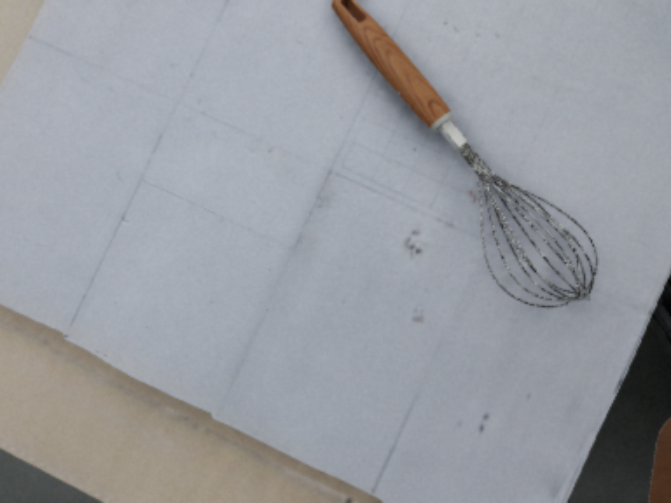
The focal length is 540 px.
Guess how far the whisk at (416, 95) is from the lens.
The whisk at (416, 95) sits about 37.2 centimetres away.
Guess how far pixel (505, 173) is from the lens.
Pixel (505, 173) sits about 38.9 centimetres away.
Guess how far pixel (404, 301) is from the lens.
Pixel (404, 301) sits about 38.4 centimetres away.
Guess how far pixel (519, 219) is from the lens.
Pixel (519, 219) sits about 38.7 centimetres away.
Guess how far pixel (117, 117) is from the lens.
Pixel (117, 117) sits about 39.6 centimetres away.
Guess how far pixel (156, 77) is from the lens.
Pixel (156, 77) sits about 39.8 centimetres away.
